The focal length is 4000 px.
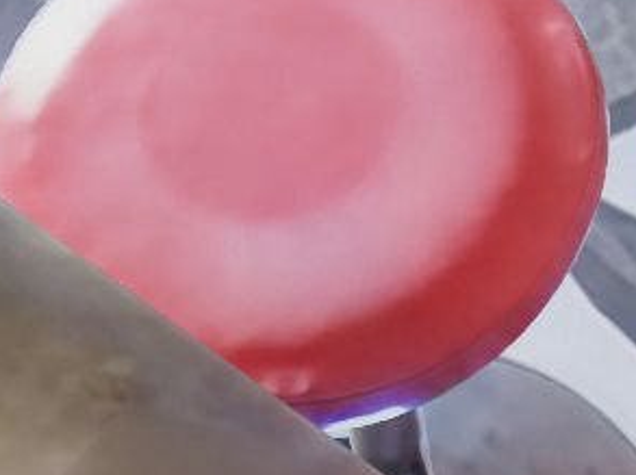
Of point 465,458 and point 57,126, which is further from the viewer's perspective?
point 465,458

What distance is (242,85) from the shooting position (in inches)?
90.58

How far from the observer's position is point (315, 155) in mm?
2270

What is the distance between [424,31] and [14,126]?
24.5 cm

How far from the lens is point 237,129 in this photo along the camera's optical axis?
89.98 inches

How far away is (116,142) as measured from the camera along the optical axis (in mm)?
2301

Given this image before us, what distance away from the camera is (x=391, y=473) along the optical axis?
2.610 m

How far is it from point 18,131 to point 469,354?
0.305 meters

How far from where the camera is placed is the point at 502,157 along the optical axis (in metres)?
2.274

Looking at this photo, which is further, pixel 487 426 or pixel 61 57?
pixel 487 426

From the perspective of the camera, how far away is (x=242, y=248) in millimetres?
2251

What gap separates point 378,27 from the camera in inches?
91.10

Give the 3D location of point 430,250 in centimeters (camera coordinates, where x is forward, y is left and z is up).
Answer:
(224.5, -6.3, -0.7)

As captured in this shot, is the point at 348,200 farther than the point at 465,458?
No

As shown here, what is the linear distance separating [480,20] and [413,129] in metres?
0.092

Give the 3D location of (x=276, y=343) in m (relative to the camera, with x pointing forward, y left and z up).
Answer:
(2.230, 0.023, -0.059)

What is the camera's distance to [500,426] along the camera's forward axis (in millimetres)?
2860

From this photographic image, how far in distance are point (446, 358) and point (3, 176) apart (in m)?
0.289

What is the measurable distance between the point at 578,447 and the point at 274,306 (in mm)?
657

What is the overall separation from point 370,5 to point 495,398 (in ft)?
2.012

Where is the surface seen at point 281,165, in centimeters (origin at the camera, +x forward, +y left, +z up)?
(226.9, 2.1, 4.1)
